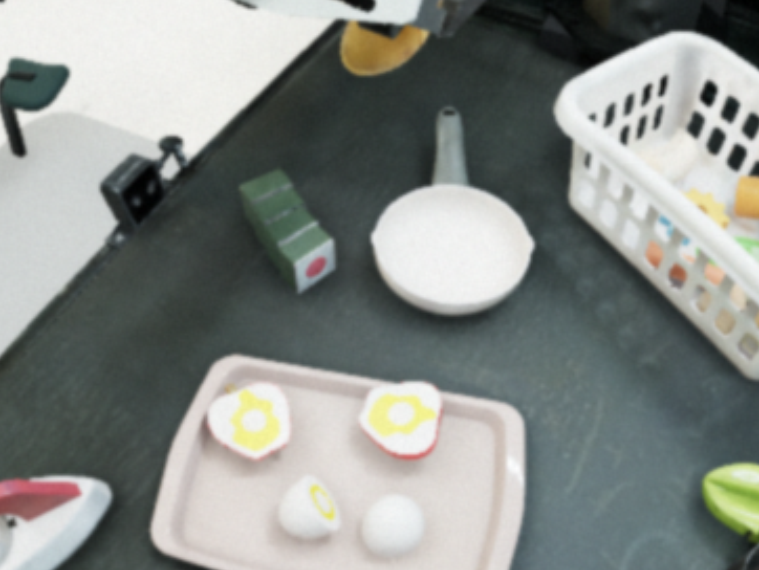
How wide do my fingers need to spread to hold the toy apple at column 254, row 409? In millimeters, please. Answer in JSON. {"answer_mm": 53}
